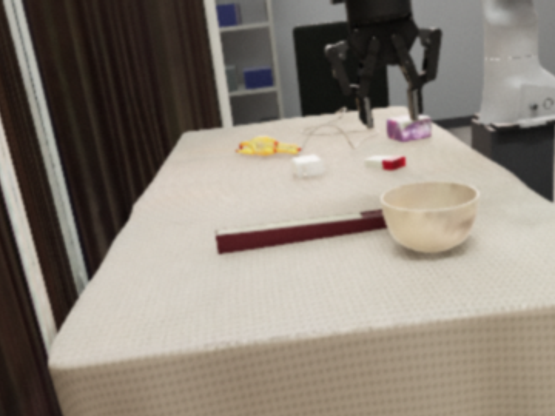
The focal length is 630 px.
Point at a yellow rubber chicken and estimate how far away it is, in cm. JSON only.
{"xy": [264, 145], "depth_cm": 131.8}
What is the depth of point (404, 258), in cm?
74.2
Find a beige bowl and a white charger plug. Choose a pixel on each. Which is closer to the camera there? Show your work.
Beige bowl: at (443, 204), depth ≈ 80.3 cm
White charger plug: at (316, 165), depth ≈ 113.2 cm
Comparison: 80.3 < 113.2
Closer: beige bowl
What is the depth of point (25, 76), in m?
1.599
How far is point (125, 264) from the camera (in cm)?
81.9
